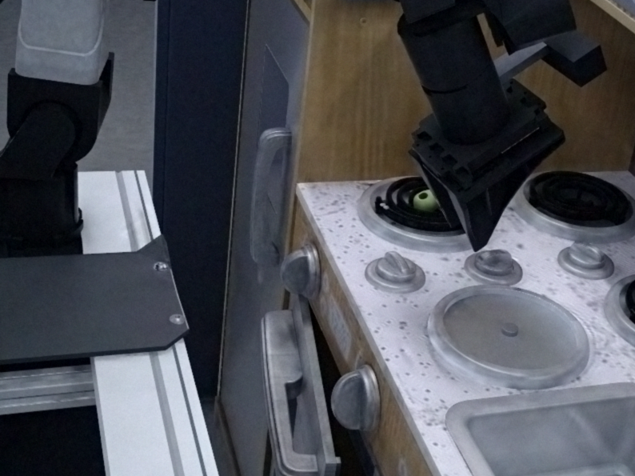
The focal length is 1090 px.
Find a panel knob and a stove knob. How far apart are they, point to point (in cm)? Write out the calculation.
Panel knob: pixel (351, 388), depth ≈ 88.5 cm
Stove knob: pixel (589, 261), depth ≈ 100.8 cm
Difference in the image plane ≈ 23.5 cm
Depth difference = 100.8 - 88.5 = 12.3 cm
Straight-line distance = √(difference in the image plane² + depth difference²) = √(23.5² + 12.3²) = 26.5 cm
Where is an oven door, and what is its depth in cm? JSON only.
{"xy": [306, 468], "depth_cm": 91.9}
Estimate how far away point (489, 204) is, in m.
0.858
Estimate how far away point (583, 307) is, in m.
0.958
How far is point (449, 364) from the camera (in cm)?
85.8
